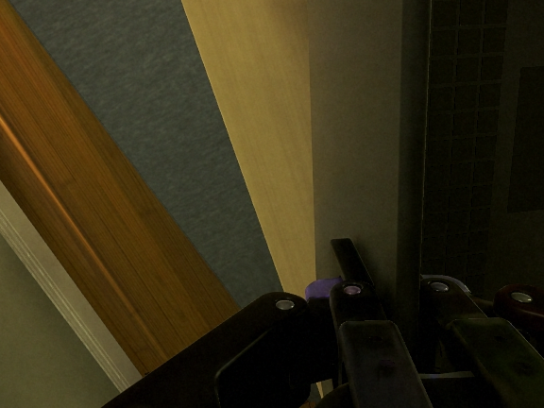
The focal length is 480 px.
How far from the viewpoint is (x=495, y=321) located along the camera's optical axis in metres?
0.100

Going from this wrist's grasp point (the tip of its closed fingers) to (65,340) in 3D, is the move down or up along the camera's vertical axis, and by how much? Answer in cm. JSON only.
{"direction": "down", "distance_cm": 34.7}

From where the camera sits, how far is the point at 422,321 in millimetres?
124

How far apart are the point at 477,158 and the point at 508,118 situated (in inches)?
1.41

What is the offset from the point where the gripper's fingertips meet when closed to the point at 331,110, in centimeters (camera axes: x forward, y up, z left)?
(3.8, 6.2, 0.6)

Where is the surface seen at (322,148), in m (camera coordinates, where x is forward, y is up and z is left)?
(0.257, 0.030, -0.027)

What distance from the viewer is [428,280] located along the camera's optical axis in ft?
0.418

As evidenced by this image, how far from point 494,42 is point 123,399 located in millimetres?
339

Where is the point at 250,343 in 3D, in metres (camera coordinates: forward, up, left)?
(0.103, -0.030, 0.005)

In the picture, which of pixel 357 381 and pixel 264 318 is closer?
pixel 357 381

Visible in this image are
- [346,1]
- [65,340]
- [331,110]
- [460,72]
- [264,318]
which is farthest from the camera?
[65,340]

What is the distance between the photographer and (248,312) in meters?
0.114

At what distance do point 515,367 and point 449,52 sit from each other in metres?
0.288

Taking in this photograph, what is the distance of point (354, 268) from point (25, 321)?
1.236 meters

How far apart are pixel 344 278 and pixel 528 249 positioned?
31.2cm

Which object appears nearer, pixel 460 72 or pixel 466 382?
pixel 466 382

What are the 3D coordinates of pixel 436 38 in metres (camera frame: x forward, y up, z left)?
(0.324, 0.112, -0.112)

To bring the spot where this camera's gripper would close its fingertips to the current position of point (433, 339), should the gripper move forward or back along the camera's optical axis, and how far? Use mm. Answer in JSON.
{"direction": "back", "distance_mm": 47}

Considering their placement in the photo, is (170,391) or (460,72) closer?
(170,391)

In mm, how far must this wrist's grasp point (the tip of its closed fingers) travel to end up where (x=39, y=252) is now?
1365

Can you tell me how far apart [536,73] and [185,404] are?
1.168 feet

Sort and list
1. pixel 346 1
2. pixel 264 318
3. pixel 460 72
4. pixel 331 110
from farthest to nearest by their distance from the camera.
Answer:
1. pixel 460 72
2. pixel 331 110
3. pixel 346 1
4. pixel 264 318

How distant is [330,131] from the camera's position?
220 mm

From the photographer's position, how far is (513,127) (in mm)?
354

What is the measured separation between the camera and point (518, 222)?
1.243 ft

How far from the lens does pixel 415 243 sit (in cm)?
10.6

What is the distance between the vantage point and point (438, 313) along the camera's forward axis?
11.2 centimetres
